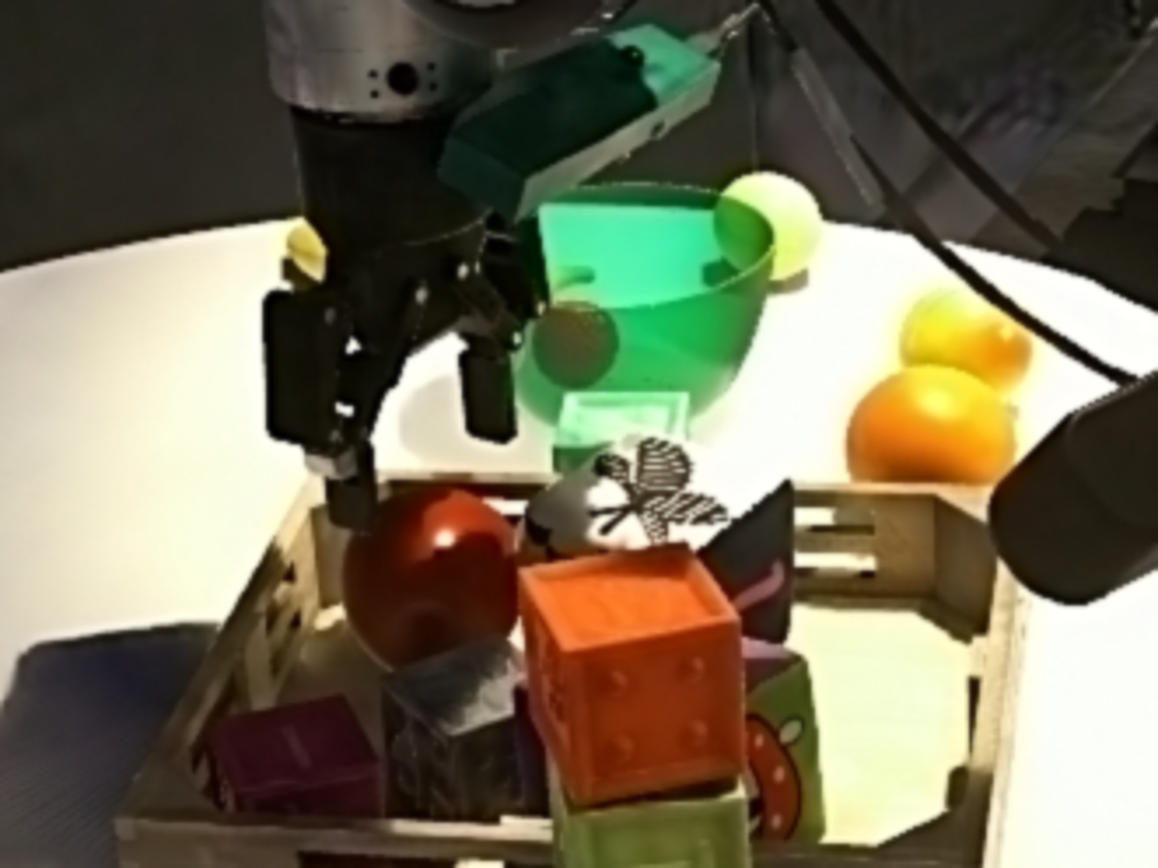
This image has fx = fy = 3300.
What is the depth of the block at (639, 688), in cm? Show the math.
Physical span ≈ 7.4 cm
Edges: (615, 553), (657, 790)
Span in the image = √((657 - 615)² + (790 - 553)²) = 241 px
Depth = focal length × physical span / span in the image = 3300 × 7.4 / 241 = 101.3 cm
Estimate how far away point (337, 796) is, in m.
1.18
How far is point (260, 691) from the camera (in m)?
1.29
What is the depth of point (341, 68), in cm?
119.7
